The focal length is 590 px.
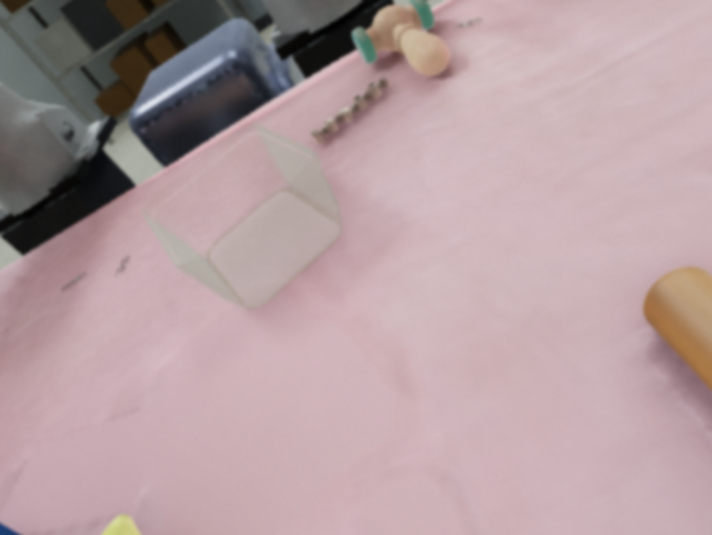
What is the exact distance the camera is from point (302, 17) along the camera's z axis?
2.335 feet

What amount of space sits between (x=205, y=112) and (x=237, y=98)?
0.164 feet

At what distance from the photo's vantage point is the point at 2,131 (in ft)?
2.570

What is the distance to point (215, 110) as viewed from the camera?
82.8 centimetres

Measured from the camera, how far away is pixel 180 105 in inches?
32.22

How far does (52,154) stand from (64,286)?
0.341m

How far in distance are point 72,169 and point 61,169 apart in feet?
0.046

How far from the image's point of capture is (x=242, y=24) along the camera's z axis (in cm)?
90.3

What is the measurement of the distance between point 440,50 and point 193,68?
1.565 ft

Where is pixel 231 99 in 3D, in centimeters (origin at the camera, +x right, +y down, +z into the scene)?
(-17.5, -23.7, 82.1)

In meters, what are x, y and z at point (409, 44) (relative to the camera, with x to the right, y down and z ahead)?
(0.044, -0.184, 0.479)

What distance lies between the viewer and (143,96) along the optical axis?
2.812 feet

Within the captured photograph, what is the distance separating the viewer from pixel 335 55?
28.75 inches

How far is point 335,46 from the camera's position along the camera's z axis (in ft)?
2.373
